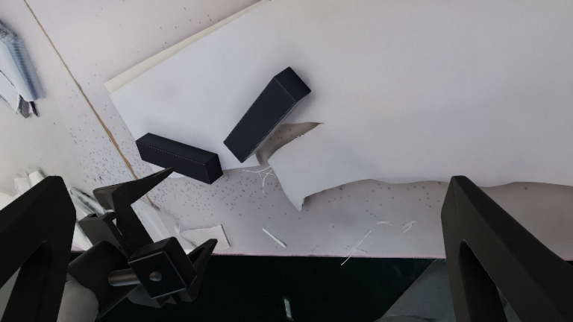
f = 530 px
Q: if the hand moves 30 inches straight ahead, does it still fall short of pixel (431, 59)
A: no
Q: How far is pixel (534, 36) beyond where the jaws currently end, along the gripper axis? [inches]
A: 9.7 inches
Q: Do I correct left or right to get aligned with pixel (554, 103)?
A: right
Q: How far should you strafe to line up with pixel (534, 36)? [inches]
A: right: 7.2 inches
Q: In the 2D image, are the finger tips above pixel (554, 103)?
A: no
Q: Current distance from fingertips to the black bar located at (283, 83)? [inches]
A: 16.1 inches
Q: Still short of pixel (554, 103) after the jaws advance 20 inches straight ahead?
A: no
